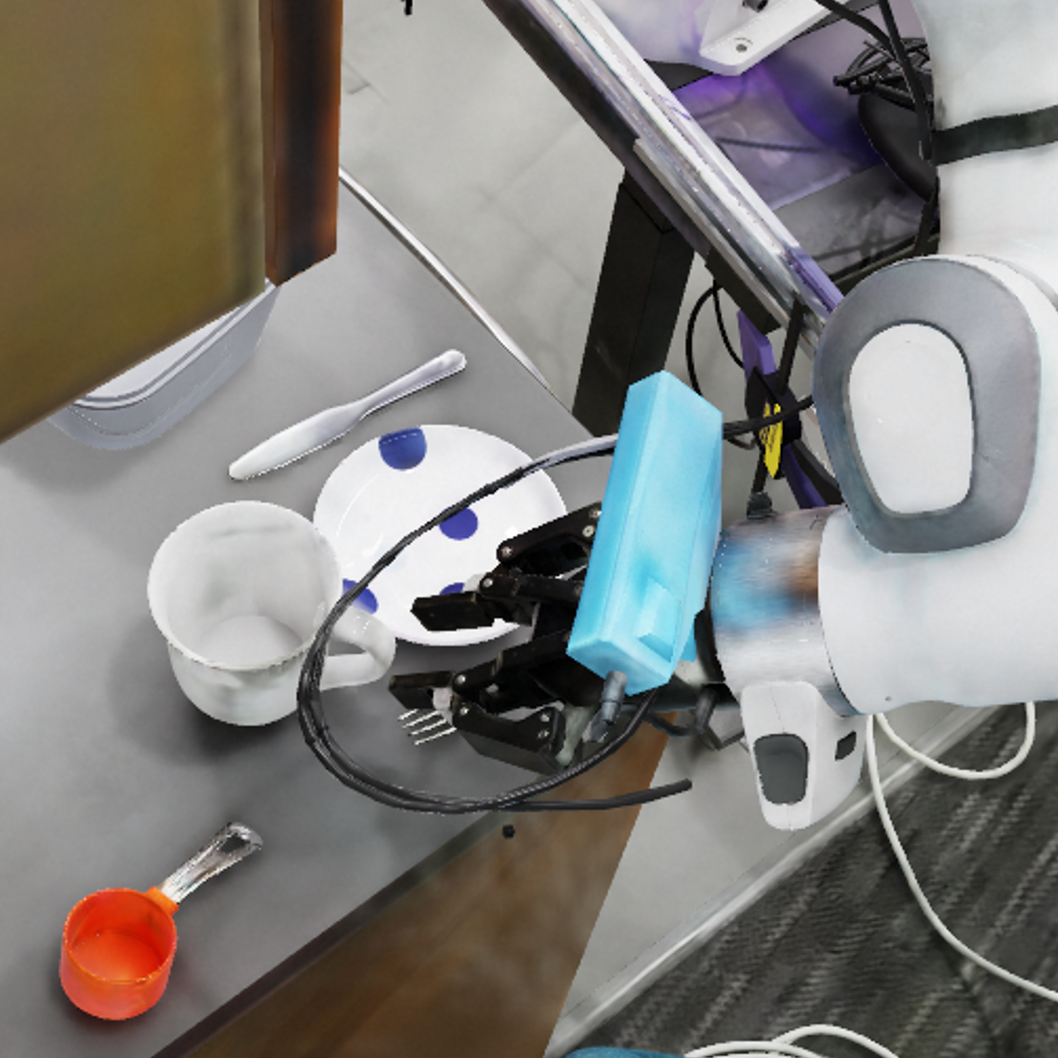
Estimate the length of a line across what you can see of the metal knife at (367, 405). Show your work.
Physical size ≈ 15.7 cm
Opposite edges: (229, 475), (464, 357)
Size in the image = √((464 − 229)² + (475 − 357)²) = 263 px
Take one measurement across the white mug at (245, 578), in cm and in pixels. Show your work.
Physical size ≈ 10.8 cm
Opposite edges: (195, 705), (276, 504)
Size in the image = √((276 − 195)² + (705 − 504)²) = 217 px
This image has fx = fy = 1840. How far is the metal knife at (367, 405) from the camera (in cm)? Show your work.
Depth = focal length × physical size / size in the image = 1840 × 15.7 / 263 = 109.8 cm
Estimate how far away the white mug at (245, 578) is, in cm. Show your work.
Depth = focal length × physical size / size in the image = 1840 × 10.8 / 217 = 91.6 cm
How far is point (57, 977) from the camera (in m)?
0.881
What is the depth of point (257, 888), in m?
0.906
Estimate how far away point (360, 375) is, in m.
1.067
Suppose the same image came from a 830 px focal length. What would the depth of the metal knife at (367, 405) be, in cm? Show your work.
Depth = focal length × physical size / size in the image = 830 × 15.7 / 263 = 49.5 cm
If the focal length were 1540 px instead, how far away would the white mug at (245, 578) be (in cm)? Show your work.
Depth = focal length × physical size / size in the image = 1540 × 10.8 / 217 = 76.6 cm
